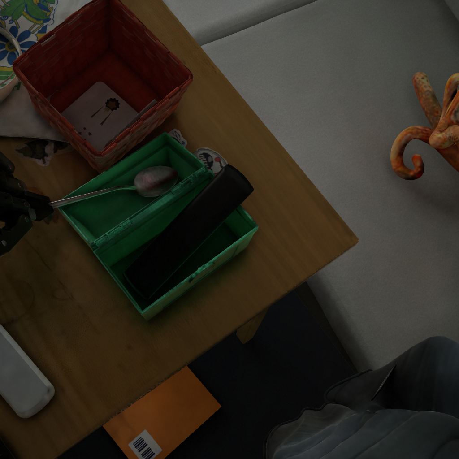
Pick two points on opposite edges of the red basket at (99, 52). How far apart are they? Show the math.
True size ~ 13.7 cm
Opposite edges: (53, 29), (151, 131)
Size in pixels = sqrt((151 - 53)**2 + (131 - 29)**2) = 141 px
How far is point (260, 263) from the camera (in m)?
0.664
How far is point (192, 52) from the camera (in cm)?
74.5
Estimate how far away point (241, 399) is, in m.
1.129
